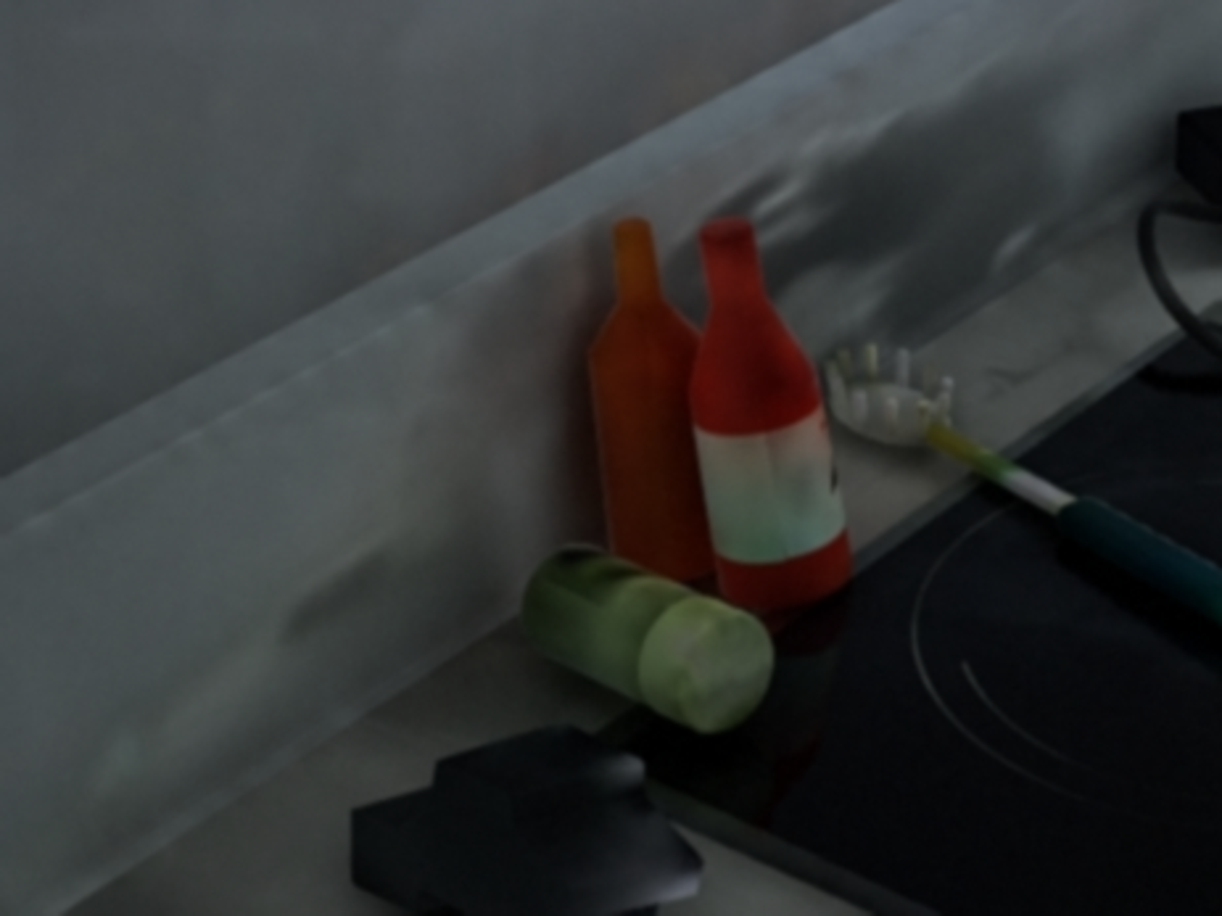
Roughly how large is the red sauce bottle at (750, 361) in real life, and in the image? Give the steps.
Real size ≈ 10.7 cm
Edges: (727, 219), (791, 606)
Apparent size = √((791 − 727)² + (606 − 219)²) = 392 px
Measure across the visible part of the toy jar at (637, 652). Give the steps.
Real size ≈ 3.0 cm
Edges: (619, 691), (672, 583)
Apparent size = √((672 − 619)² + (691 − 583)²) = 120 px
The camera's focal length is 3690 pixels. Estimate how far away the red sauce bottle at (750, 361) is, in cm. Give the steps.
Depth = focal length × real size / apparent size = 3690 × 10.7 / 392 = 100.7 cm
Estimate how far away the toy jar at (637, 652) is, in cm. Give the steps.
Depth = focal length × real size / apparent size = 3690 × 3.0 / 120 = 92.2 cm
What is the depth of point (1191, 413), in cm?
108.4
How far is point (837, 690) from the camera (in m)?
0.951
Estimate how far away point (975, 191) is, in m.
1.140
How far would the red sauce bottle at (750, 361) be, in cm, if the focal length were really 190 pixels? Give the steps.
Depth = focal length × real size / apparent size = 190 × 10.7 / 392 = 5.2 cm
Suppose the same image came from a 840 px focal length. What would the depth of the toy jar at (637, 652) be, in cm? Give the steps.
Depth = focal length × real size / apparent size = 840 × 3.0 / 120 = 21.0 cm
